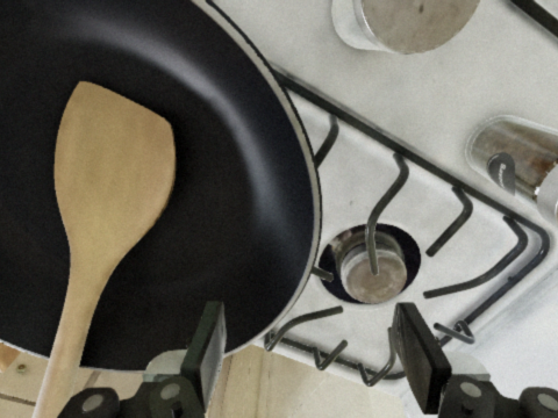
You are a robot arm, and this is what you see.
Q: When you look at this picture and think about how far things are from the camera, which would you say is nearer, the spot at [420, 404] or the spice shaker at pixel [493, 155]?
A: spot at [420, 404]
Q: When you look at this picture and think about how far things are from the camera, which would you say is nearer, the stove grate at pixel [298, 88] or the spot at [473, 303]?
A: stove grate at pixel [298, 88]
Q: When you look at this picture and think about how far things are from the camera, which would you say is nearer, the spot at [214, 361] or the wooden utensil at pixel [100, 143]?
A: spot at [214, 361]
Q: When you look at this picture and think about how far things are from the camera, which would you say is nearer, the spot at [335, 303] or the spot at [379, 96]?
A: spot at [379, 96]
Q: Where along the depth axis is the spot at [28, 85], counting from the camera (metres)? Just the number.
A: 0.19
